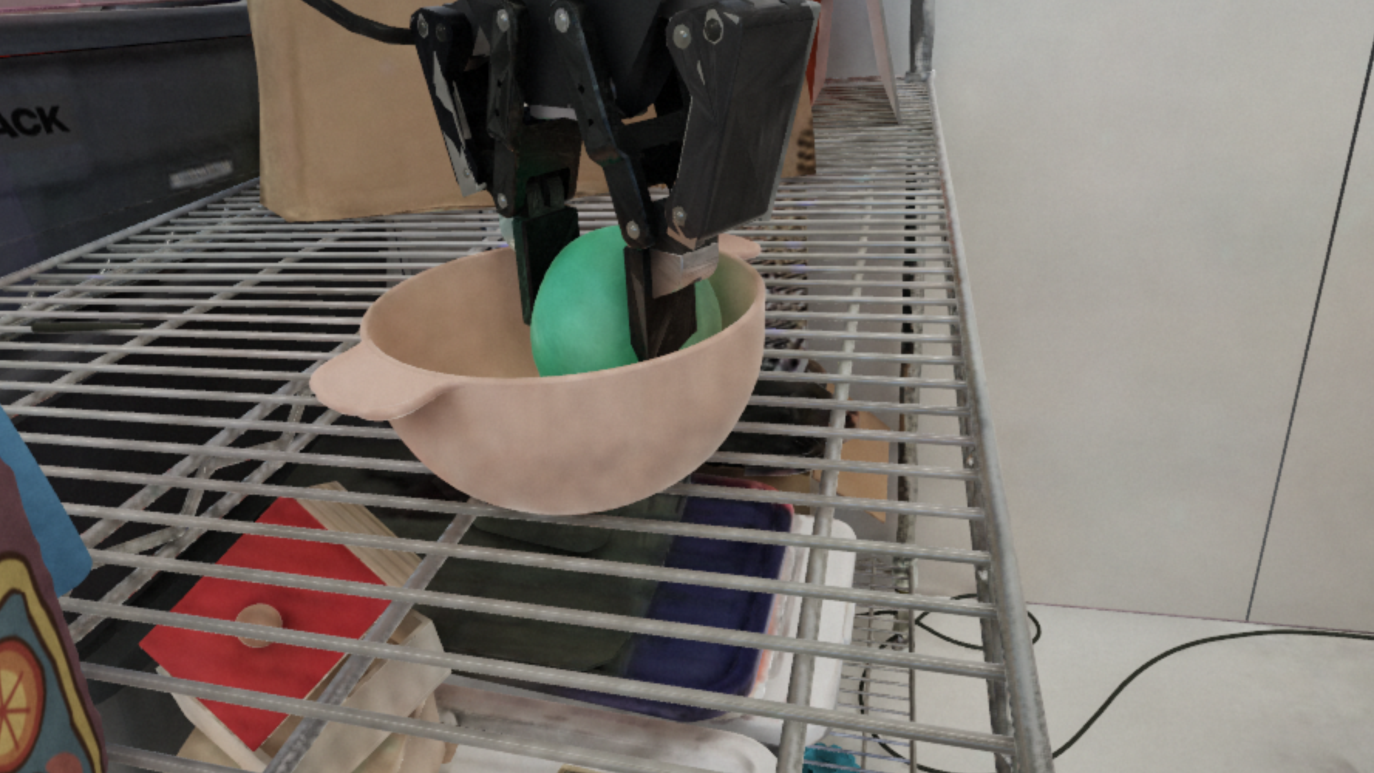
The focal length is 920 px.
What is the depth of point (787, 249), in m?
1.09
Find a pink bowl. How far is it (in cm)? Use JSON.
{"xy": [458, 415], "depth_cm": 23.0}
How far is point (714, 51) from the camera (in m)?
0.21
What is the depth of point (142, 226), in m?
0.64
